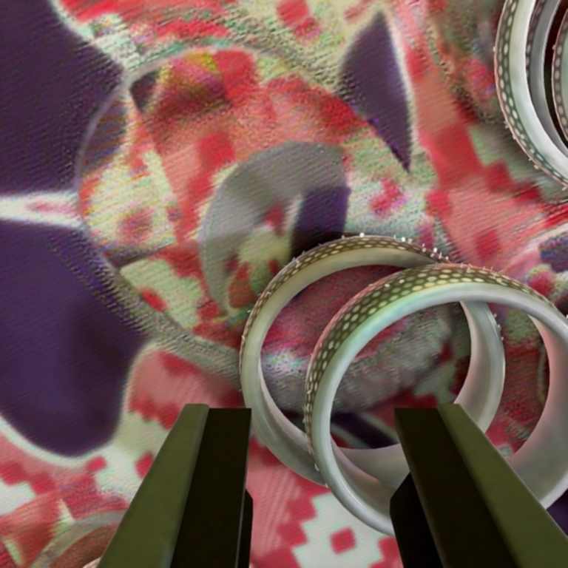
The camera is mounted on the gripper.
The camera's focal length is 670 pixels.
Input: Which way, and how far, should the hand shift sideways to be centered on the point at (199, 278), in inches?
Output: Measured left/right from the fingertips, the point at (199, 278) sits 1.1 in to the left.
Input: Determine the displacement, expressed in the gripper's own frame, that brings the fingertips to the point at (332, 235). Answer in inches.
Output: Measured from the fingertips in the tool frame, the point at (332, 235) lies 0.2 in to the right, 1.2 in up and 2.5 in forward.
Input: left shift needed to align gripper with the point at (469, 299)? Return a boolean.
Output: false
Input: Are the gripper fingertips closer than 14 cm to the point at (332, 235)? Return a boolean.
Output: true
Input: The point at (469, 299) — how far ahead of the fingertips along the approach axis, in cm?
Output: The approach-axis offset between the TCP and the point at (469, 299) is 2.7 cm.
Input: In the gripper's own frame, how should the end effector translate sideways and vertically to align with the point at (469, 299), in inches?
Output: To line the gripper up with the point at (469, 299) in its own frame, it should move 1.3 in to the right and 0.9 in up.
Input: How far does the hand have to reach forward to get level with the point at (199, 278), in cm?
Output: The point at (199, 278) lies ahead of the gripper tips, along the gripper axis, by 6.3 cm.
